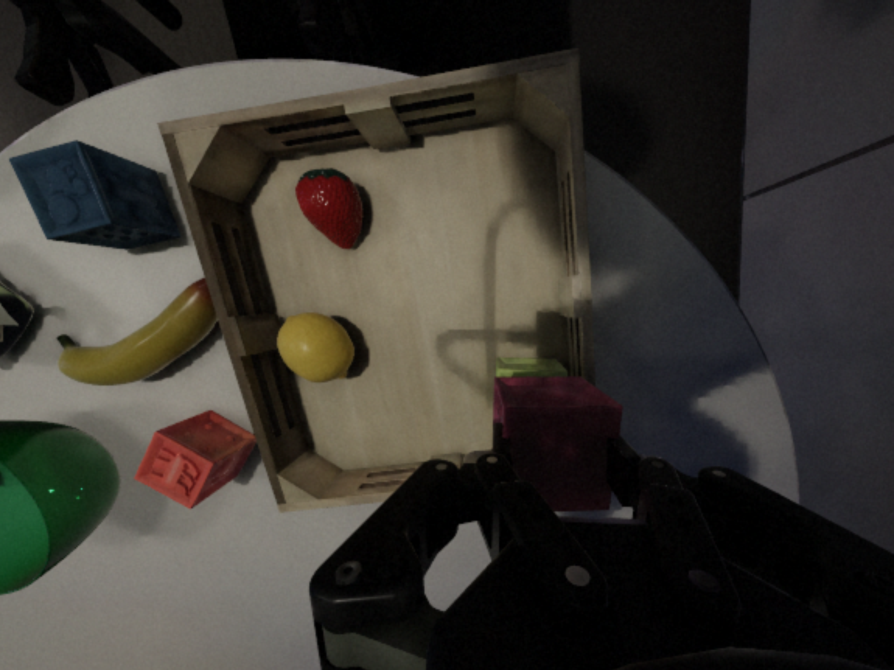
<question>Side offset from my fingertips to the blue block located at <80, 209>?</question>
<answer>328 mm left</answer>
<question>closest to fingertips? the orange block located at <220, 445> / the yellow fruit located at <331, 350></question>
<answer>the yellow fruit</answer>
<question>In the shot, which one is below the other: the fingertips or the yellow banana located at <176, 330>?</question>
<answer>the fingertips</answer>
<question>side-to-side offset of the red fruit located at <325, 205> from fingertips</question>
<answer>153 mm left</answer>
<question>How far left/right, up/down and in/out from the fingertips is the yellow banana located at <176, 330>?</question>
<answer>296 mm left; 45 mm up; 105 mm forward</answer>
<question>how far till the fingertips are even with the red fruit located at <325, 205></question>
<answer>~94 mm</answer>
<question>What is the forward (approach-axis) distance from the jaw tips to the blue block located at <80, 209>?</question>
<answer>~86 mm</answer>
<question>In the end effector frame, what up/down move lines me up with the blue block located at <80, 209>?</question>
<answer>134 mm up</answer>
